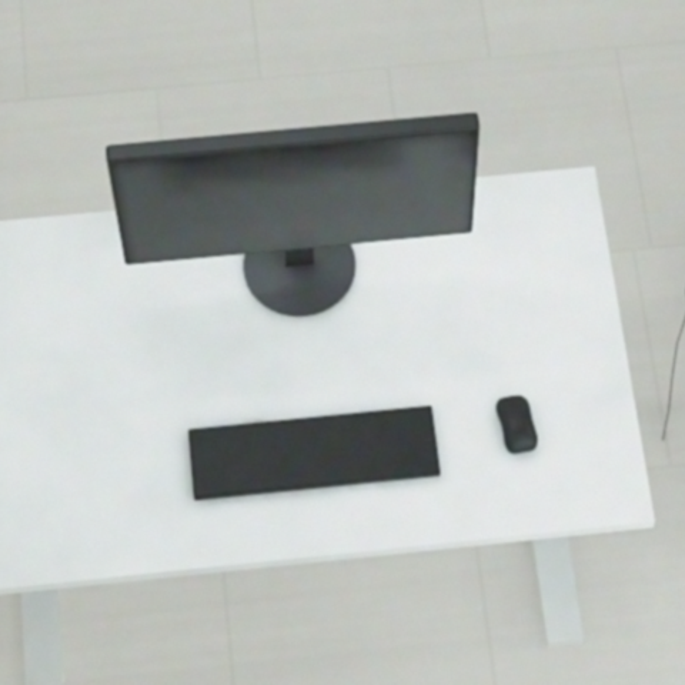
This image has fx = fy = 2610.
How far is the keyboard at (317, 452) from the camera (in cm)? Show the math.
Real span ≈ 41.8 cm
Endpoints: (191, 465), (436, 440)
Span in pixels = √((436 - 191)² + (465 - 440)²) = 246 px
Distance from the camera = focal length × real span / span in pixels = 2610 × 41.8 / 246 = 443.5 cm
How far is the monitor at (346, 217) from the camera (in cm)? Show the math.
Real span ≈ 59.9 cm
Endpoints: (120, 238), (475, 206)
Span in pixels = √((475 - 120)² + (238 - 206)²) = 356 px
Distance from the camera = focal length × real span / span in pixels = 2610 × 59.9 / 356 = 439.2 cm
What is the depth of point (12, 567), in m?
4.342
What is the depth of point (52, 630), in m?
5.013
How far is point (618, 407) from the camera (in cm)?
450.7
